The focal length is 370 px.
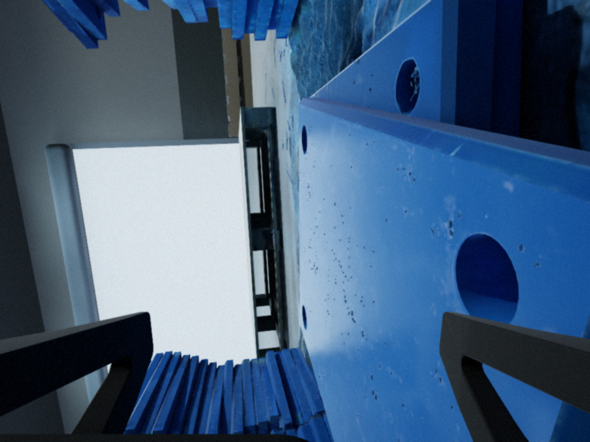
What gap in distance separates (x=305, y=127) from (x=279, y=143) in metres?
1.28

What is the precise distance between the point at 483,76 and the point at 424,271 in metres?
0.12

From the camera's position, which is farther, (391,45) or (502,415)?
(391,45)

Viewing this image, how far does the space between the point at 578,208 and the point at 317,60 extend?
0.88 m

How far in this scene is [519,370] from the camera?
7.7 cm

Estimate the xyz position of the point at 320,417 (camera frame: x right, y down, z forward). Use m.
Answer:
(0.058, 0.457, 0.871)

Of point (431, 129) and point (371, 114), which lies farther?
point (371, 114)

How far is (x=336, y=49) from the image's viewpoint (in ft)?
2.28

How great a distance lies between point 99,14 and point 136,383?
46.22 inches

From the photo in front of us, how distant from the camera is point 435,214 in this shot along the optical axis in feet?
0.61

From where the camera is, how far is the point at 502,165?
5.52 inches

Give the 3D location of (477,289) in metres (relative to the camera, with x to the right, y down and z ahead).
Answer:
(0.083, 0.032, 0.172)

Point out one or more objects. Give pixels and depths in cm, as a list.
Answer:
- pallet (269, 231): 187.2 cm

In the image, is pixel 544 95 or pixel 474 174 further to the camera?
pixel 544 95

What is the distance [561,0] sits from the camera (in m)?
0.22

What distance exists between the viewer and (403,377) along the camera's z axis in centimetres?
23.7

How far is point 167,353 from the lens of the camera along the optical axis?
1315mm

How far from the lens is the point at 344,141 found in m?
0.33
